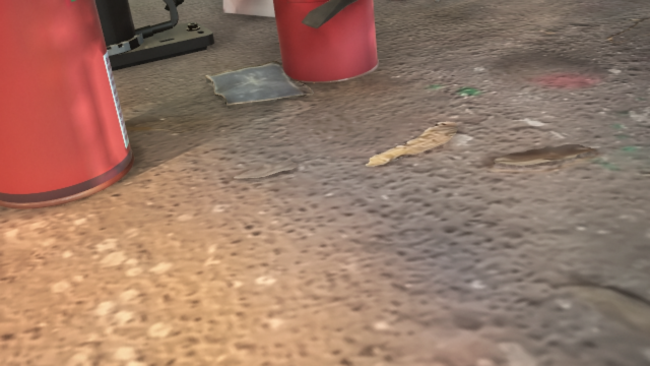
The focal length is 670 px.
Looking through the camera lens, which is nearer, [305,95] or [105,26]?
[305,95]

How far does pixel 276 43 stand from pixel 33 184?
318 mm

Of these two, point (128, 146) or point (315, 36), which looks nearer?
point (128, 146)

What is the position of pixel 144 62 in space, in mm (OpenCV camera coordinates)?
(-169, -113, 626)

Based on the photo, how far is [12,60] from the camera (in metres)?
0.34

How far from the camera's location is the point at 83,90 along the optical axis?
0.37 metres

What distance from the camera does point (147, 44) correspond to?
0.63 m

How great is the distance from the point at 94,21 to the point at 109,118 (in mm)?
55

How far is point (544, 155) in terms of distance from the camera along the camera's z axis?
369mm

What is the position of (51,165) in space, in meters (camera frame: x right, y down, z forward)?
(-0.151, -0.010, 0.369)

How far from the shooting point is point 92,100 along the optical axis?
37.4 centimetres

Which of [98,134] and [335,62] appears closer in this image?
[98,134]

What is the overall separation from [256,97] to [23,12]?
0.19 meters

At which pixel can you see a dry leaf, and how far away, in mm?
(433, 134), 409 mm

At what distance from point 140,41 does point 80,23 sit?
0.28m

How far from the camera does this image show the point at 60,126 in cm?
36.3

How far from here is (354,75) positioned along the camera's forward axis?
20.49 inches

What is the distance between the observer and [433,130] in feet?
1.36
